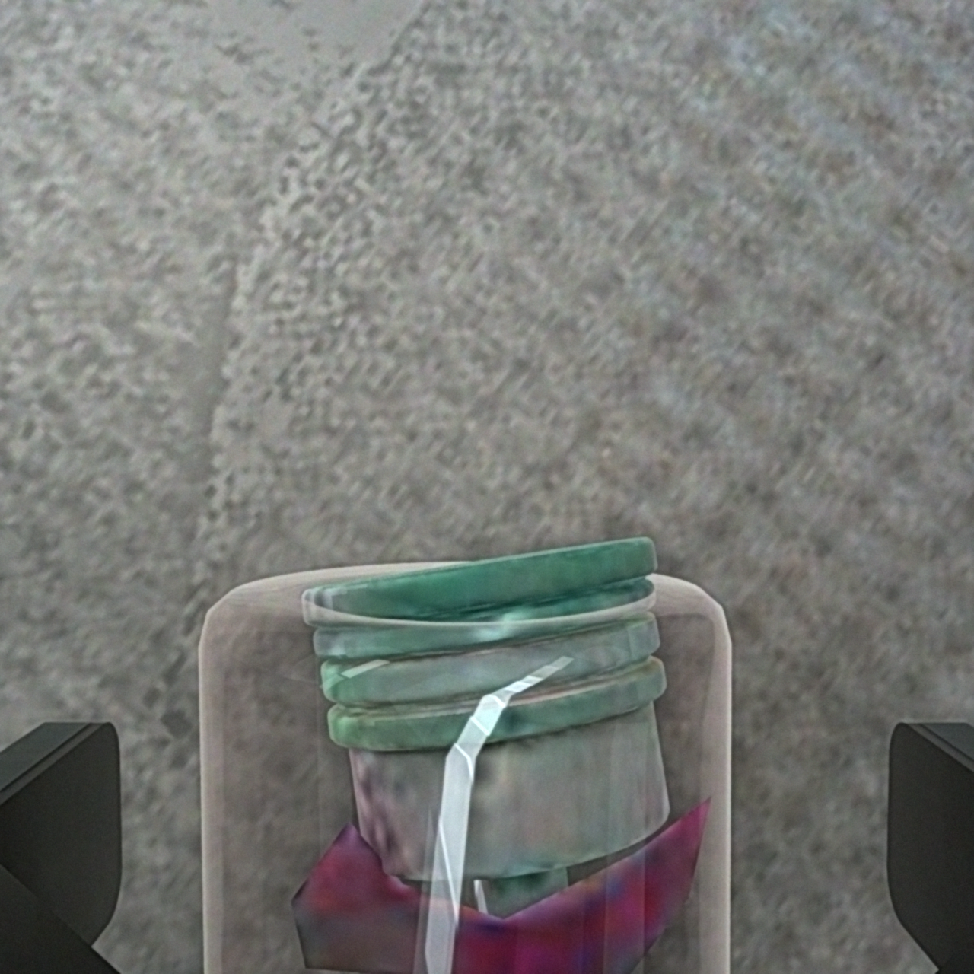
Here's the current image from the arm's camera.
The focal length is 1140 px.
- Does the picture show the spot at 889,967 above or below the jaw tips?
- below
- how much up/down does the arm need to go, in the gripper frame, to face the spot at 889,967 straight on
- down: 1.3 inches
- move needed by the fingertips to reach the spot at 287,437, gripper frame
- left: 1.1 inches, up: 1.6 inches, forward: 1.0 inches
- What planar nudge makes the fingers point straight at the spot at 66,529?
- left: 2.3 inches, up: 1.1 inches
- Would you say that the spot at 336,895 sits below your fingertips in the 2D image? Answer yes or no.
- yes
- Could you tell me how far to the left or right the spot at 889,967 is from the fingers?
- right: 2.1 inches
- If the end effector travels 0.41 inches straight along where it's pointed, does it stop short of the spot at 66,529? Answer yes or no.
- yes
